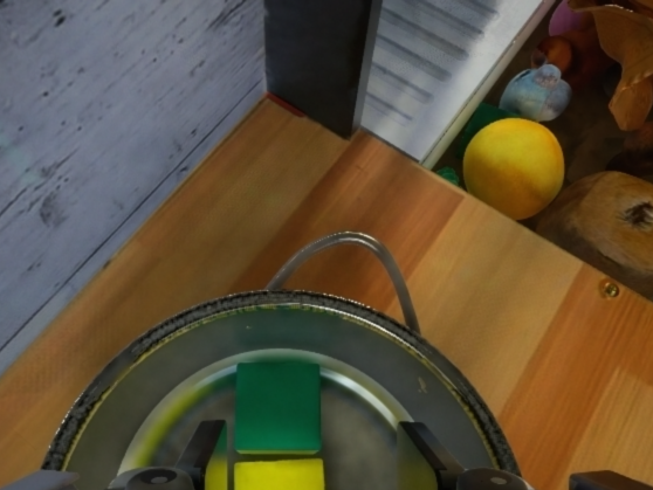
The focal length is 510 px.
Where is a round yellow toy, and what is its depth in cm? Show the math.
Position in the image: (496, 165)
Edge pixels: (471, 139), (559, 191)
Span in the image = √((559 - 471)² + (191 - 139)²) = 102 px
True span ≈ 6.0 cm
Depth = focal length × true span / span in the image = 510 × 6.0 / 102 = 30.0 cm
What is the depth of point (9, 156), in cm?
14.8
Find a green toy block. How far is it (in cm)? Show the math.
Position in the image: (286, 422)
Edge pixels: (277, 362), (277, 453)
Span in the image = 453 - 362 = 91 px
True span ≈ 3.0 cm
Depth = focal length × true span / span in the image = 510 × 3.0 / 91 = 16.8 cm
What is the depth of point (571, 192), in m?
0.296
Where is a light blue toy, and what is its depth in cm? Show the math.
Position in the image: (547, 98)
Edge pixels: (512, 79), (566, 106)
Span in the image = √((566 - 512)² + (106 - 79)²) = 60 px
True span ≈ 4.0 cm
Depth = focal length × true span / span in the image = 510 × 4.0 / 60 = 34.0 cm
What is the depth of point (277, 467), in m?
0.166
